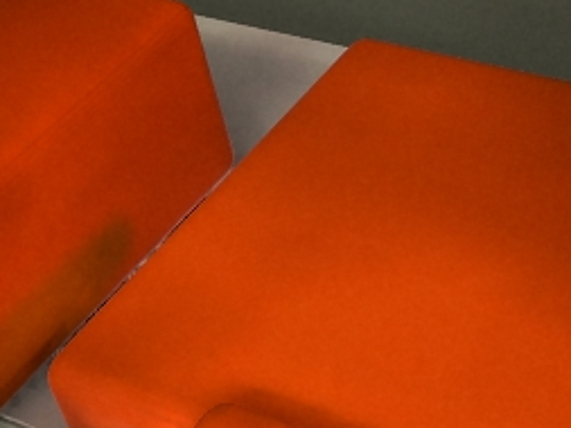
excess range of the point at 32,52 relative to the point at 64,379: 186 mm.
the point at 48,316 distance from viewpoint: 916 mm.
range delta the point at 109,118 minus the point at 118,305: 133 mm.
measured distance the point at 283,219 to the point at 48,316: 194 mm.
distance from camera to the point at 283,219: 809 mm.
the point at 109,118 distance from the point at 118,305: 175 mm.
